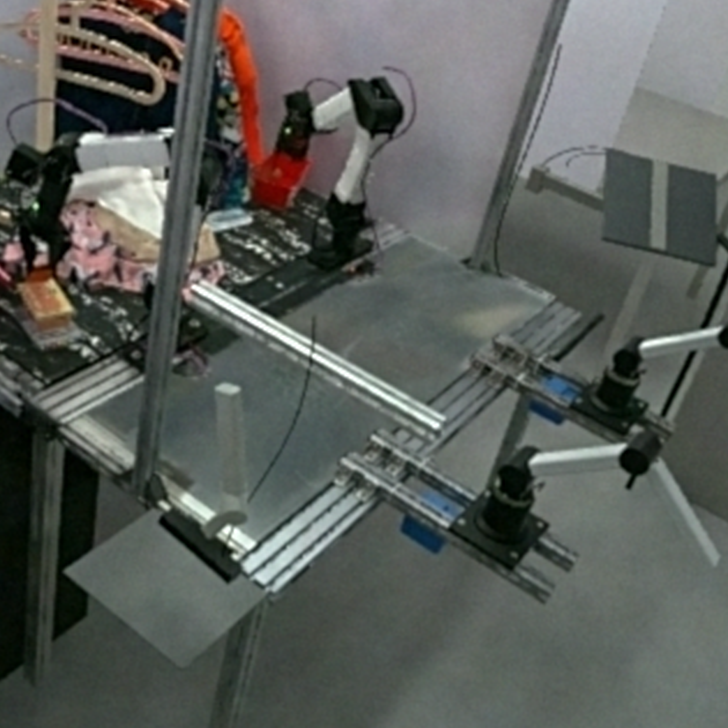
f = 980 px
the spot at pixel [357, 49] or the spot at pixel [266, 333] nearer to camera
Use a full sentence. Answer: When the spot at pixel [357, 49] and the spot at pixel [266, 333] are compared by distance to the camera, the closer is the spot at pixel [266, 333].
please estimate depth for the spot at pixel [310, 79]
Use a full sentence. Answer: The spot at pixel [310, 79] lies at roughly 2.54 m from the camera.
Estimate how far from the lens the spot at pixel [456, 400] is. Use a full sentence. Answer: The spot at pixel [456, 400] is at a depth of 2.04 m.
